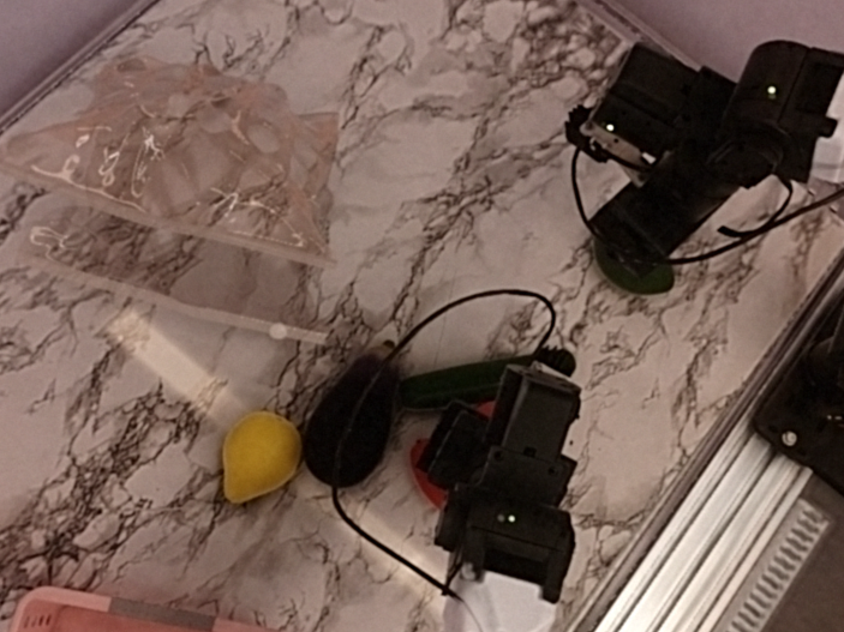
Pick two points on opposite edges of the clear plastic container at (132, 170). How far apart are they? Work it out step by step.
Real size ≈ 23.2 cm
Edges: (13, 138), (318, 221)
Size in the image = √((318 − 13)² + (221 − 138)²) = 316 px
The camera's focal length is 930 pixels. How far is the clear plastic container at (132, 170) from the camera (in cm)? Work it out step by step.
Depth = focal length × real size / size in the image = 930 × 23.2 / 316 = 68.3 cm
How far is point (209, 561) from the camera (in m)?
0.810
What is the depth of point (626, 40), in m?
1.035
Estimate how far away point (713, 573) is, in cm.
88.1
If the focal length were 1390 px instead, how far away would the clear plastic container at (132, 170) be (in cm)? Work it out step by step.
Depth = focal length × real size / size in the image = 1390 × 23.2 / 316 = 102.1 cm
